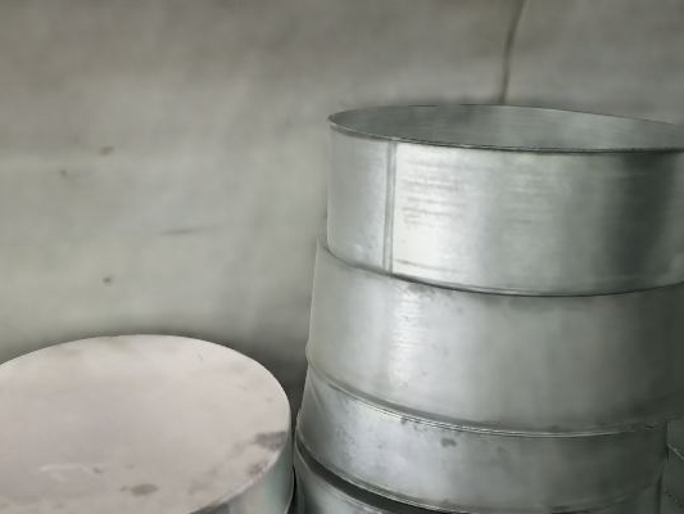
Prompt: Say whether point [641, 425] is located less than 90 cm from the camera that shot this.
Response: yes

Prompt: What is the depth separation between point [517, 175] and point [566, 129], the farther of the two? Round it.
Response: 22 cm

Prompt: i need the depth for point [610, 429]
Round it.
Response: 50 cm

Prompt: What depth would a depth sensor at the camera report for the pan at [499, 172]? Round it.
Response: 44 cm

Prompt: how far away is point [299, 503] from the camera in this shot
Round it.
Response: 59 cm

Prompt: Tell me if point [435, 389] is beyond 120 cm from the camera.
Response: no

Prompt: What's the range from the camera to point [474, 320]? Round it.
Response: 48 cm

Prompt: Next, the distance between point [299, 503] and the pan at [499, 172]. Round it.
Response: 28 cm

